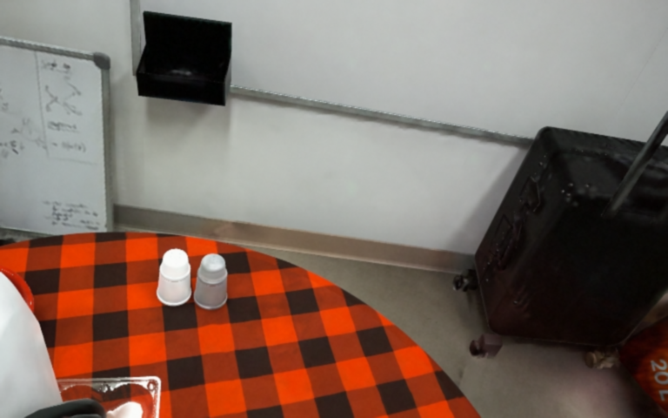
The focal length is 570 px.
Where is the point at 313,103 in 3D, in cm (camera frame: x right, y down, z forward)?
(-5.3, -27.4, 148.1)

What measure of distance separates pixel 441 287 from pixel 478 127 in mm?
588

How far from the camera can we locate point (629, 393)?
1712 mm

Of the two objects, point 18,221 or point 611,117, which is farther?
point 18,221

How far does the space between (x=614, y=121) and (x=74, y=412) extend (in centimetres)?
161.1

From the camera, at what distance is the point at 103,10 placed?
1.336 metres

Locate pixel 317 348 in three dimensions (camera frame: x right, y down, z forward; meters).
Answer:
(-0.020, 0.177, 0.725)

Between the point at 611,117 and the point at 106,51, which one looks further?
the point at 611,117

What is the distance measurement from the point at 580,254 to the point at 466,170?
15.21 inches

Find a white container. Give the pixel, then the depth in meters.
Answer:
[173, 273], 0.697 meters

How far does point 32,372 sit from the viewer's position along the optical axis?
182mm

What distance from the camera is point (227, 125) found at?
1.550m

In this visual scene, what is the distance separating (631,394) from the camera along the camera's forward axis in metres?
1.711

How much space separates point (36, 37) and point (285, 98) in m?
0.617

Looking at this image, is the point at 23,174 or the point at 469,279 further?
the point at 469,279

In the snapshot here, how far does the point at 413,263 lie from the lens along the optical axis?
1.909 meters

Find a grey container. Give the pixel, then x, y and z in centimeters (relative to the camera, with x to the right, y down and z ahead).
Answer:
(207, 293), at (-15.9, 10.5, 71.7)

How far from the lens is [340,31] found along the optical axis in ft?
4.452

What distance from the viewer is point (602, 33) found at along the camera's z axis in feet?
4.462
